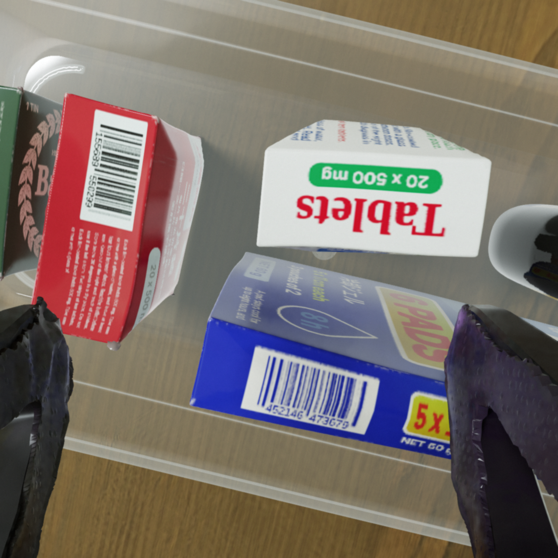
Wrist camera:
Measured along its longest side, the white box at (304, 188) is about 5 cm.
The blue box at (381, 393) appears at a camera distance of 15 cm.
